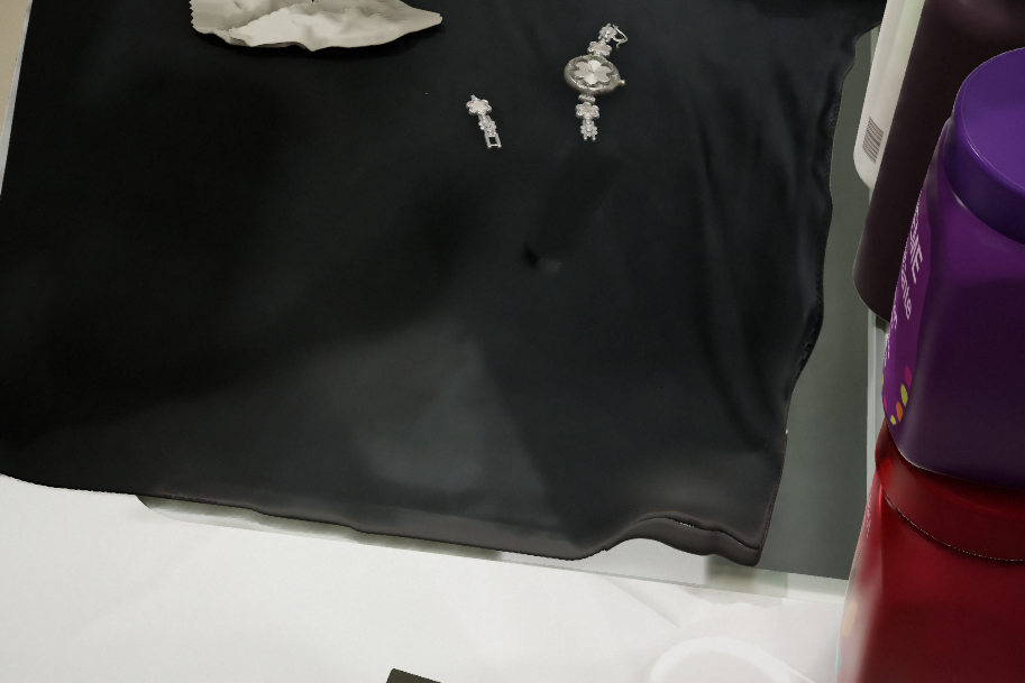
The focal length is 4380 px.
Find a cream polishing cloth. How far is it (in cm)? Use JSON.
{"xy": [247, 11], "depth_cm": 224.2}
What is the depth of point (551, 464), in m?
2.050
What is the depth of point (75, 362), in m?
2.054
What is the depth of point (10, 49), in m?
3.397
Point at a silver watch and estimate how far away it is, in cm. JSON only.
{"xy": [589, 81], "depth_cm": 223.7}
